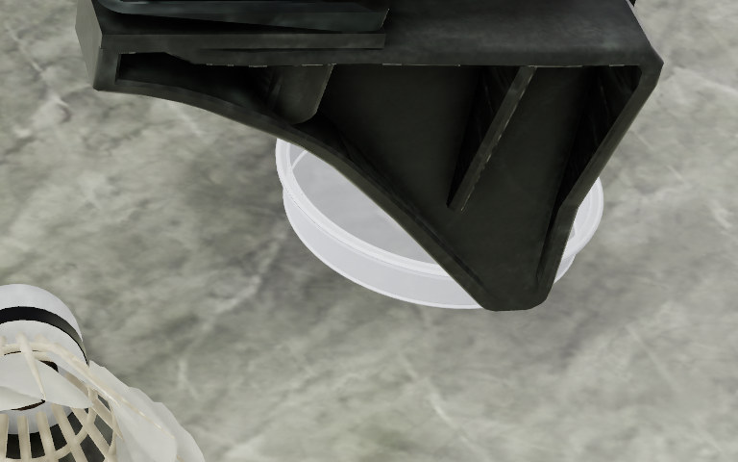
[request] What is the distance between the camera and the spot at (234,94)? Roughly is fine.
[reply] 51 cm
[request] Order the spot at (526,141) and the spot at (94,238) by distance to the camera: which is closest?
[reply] the spot at (526,141)
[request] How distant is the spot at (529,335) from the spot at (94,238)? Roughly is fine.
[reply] 10 cm
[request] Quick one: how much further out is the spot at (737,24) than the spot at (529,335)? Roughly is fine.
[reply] 10 cm
